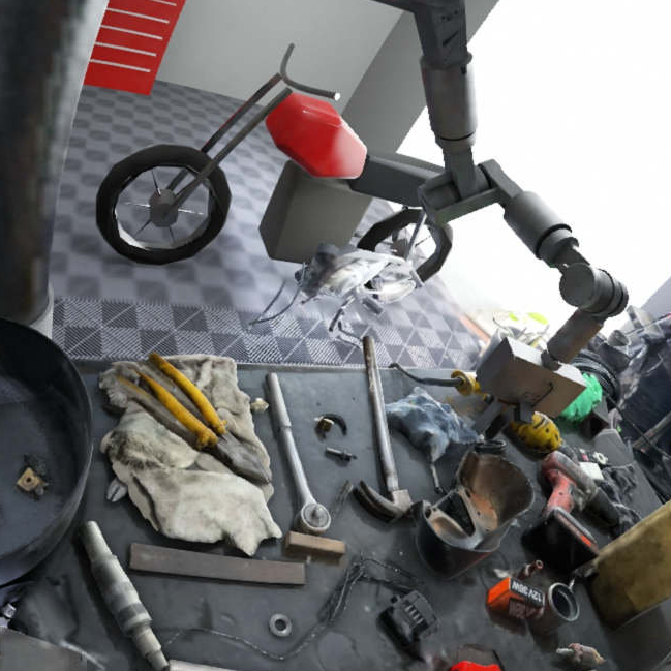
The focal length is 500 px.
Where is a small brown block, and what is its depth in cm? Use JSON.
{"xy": [306, 543], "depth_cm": 53.7}
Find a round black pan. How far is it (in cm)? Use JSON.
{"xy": [17, 372], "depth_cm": 45.3}
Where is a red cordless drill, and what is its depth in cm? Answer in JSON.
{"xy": [577, 491], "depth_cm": 84.7}
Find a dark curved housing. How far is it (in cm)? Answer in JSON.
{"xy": [500, 488], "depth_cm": 74.1}
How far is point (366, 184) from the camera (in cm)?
205.7
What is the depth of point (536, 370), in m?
0.737
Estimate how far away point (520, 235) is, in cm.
72.9
